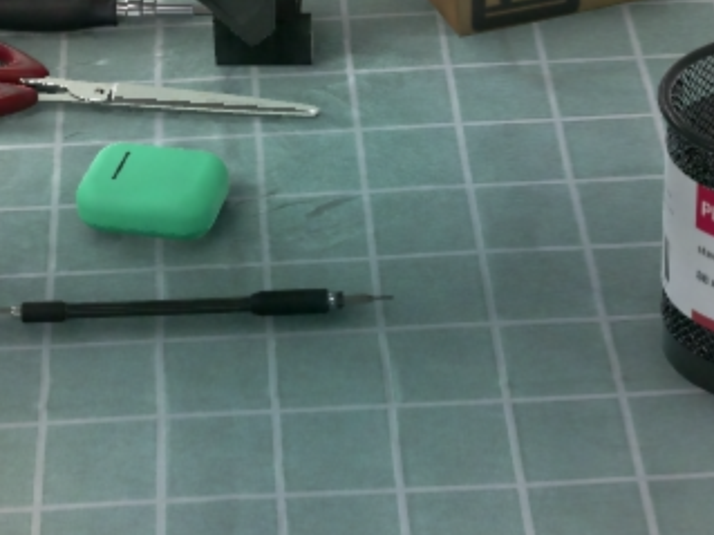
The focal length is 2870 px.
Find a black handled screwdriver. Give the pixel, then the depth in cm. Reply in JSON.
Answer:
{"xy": [36, 10], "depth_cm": 117.7}

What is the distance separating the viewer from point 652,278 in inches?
40.33

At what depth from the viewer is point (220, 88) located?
114.8 centimetres

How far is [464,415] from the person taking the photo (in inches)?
37.66

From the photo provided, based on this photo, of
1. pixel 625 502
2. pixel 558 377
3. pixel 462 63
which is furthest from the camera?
pixel 462 63

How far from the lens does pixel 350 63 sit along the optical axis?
3.815ft

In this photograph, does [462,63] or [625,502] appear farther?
[462,63]

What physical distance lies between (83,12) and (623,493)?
371 mm

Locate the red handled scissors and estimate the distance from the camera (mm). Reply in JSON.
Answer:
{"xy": [3, 81], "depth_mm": 1145}

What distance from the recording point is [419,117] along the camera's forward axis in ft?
3.689

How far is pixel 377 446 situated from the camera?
94.2 centimetres

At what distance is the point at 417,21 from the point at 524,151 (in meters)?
0.115

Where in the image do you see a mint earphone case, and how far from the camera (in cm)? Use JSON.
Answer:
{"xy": [151, 198], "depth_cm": 104.2}

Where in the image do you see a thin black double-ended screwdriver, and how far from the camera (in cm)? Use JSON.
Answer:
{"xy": [200, 305], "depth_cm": 100.2}

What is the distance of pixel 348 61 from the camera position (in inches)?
45.84

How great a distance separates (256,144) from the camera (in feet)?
3.642

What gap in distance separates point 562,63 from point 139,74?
171mm

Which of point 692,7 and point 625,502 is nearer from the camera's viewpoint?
point 625,502

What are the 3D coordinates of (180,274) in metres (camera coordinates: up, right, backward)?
(-0.002, -0.064, -1.033)

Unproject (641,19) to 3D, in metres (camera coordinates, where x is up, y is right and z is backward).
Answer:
(0.103, 0.117, -1.189)

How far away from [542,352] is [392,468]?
0.274 feet
